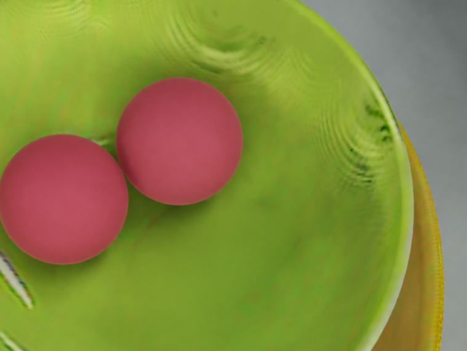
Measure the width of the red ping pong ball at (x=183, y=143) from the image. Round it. 4 centimeters
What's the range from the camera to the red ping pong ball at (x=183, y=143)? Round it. 22 centimeters
